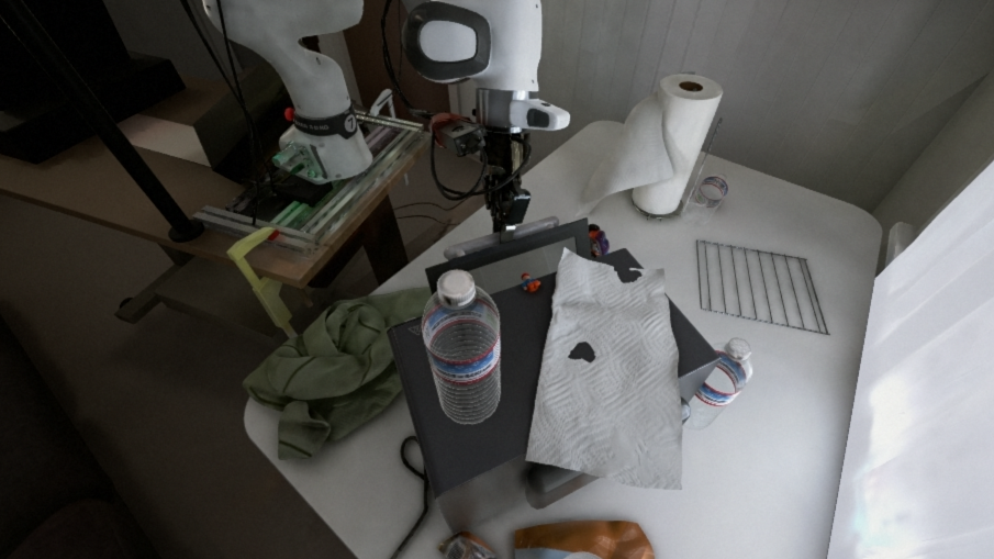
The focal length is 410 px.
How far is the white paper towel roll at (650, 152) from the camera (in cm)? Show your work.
Physical size ≈ 17.6 cm
Edges: (619, 136), (690, 173)
Size in the image = √((690 − 619)² + (173 − 136)²) = 80 px
Distance from the camera = focal length × physical size ÷ size in the image = 410 × 17.6 ÷ 80 = 90.2 cm
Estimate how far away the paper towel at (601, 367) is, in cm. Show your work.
Physical size ≈ 15.1 cm
Edges: (542, 357), (677, 380)
Size in the image = √((677 − 542)² + (380 − 357)²) = 137 px
Distance from the camera = focal length × physical size ÷ size in the image = 410 × 15.1 ÷ 137 = 45.2 cm
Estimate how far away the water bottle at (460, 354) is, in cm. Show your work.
Physical size ≈ 6.0 cm
Edges: (427, 355), (499, 354)
Size in the image = √((499 − 427)² + (355 − 354)²) = 72 px
Distance from the camera = focal length × physical size ÷ size in the image = 410 × 6.0 ÷ 72 = 34.2 cm
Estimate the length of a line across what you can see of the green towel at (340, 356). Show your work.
Physical size ≈ 18.5 cm
Edges: (313, 323), (383, 409)
Size in the image = √((383 − 313)² + (409 − 323)²) = 111 px
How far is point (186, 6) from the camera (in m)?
0.597
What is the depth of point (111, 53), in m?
1.159
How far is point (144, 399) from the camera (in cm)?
139.4
